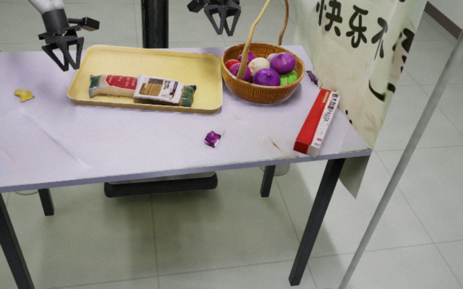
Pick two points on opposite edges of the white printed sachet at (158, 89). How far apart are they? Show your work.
Real size ≈ 13.1 cm
Edges: (136, 86), (181, 92)
Size in the image = √((181 − 136)² + (92 − 86)²) = 45 px
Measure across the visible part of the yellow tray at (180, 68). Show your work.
Real size ≈ 44.9 cm
Edges: (74, 73), (222, 84)
Size in the image = √((222 − 74)² + (84 − 73)²) = 148 px
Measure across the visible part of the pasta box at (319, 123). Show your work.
Real size ≈ 6.6 cm
Edges: (306, 117), (328, 127)
Size in the image = √((328 − 306)² + (127 − 117)²) = 24 px
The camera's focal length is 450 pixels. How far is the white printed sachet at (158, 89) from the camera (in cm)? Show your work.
Distance from the camera = focal length × real size / size in the image = 450 × 13.1 / 45 = 131.0 cm
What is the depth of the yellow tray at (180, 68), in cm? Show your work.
Distance from the camera = focal length × real size / size in the image = 450 × 44.9 / 148 = 136.5 cm
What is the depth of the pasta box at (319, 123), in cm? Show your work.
Distance from the camera = focal length × real size / size in the image = 450 × 6.6 / 24 = 123.8 cm
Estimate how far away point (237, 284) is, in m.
1.714
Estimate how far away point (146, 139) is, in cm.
117.6
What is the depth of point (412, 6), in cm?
98.8
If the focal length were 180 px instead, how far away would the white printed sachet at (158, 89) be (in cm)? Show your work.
Distance from the camera = focal length × real size / size in the image = 180 × 13.1 / 45 = 52.4 cm
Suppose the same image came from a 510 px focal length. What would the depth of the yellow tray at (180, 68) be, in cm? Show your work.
Distance from the camera = focal length × real size / size in the image = 510 × 44.9 / 148 = 154.7 cm
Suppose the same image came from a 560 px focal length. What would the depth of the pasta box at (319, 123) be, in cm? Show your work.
Distance from the camera = focal length × real size / size in the image = 560 × 6.6 / 24 = 154.0 cm
